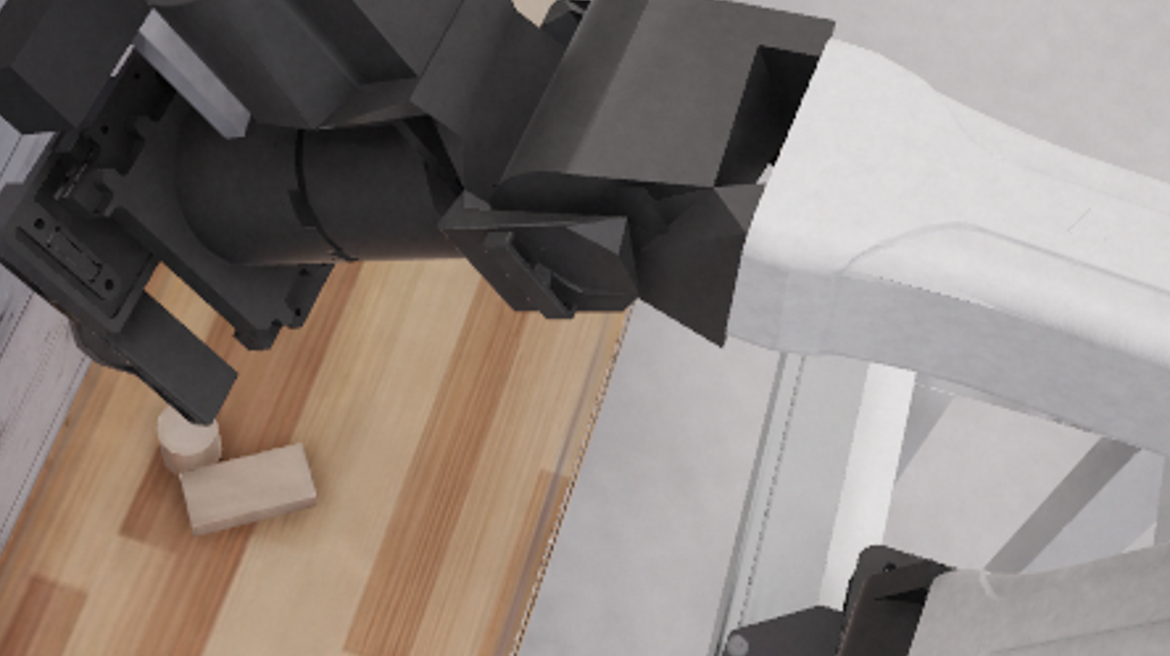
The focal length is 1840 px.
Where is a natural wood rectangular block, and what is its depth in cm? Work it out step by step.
Pixel: (267, 491)
Edge pixels: (187, 504), (310, 473)
Size in the image = sqrt((310 - 187)^2 + (504 - 473)^2) = 127 px
Physical size: about 5.9 cm
Distance = focal length * physical size / size in the image = 1840 * 5.9 / 127 = 85.5 cm
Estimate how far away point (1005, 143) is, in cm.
43.4
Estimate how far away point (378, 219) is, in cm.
49.9
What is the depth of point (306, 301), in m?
0.594
